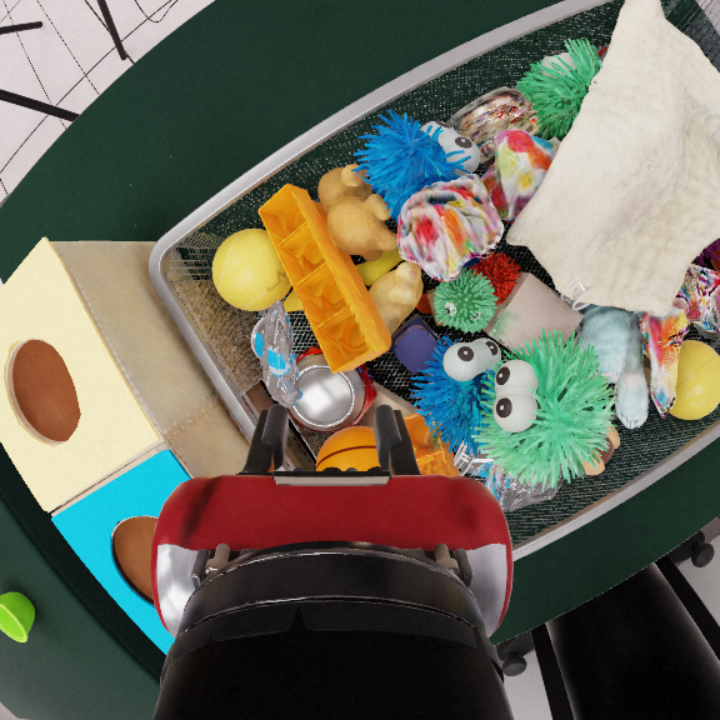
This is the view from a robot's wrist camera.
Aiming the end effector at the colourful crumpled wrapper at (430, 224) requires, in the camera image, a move up.
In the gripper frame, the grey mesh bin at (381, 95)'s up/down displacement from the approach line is 165 mm up.
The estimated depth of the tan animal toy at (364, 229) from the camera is 272 mm.
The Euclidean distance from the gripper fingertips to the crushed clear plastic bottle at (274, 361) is 70 mm.
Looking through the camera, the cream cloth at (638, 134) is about 192 mm away.
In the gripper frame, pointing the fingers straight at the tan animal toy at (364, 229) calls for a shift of 21 mm right and 81 mm up.
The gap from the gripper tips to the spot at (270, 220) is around 154 mm.
